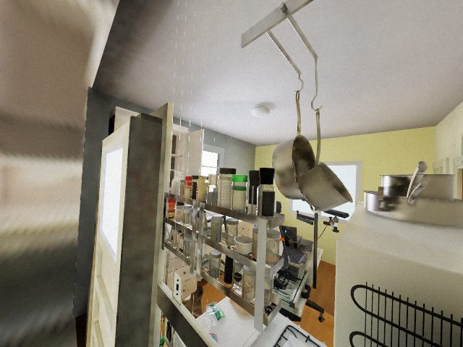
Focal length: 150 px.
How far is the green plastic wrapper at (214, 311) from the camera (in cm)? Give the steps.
Real span: about 14.1 cm
Edge pixels: (209, 303), (222, 323)
Span in pixels = sqrt((222 - 209)^2 + (323 - 303)^2) = 24 px
Distance = focal length * real span / span in pixels = 150 * 14.1 / 24 = 88.1 cm
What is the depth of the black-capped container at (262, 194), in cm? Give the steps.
Real span: about 13.3 cm
Edge pixels: (265, 217), (267, 167)
Span in pixels = sqrt((267 - 265)^2 + (217 - 167)^2) = 50 px
Distance = focal length * real span / span in pixels = 150 * 13.3 / 50 = 39.9 cm
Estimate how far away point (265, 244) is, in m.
0.393
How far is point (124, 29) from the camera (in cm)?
102.0
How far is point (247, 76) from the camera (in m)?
1.446
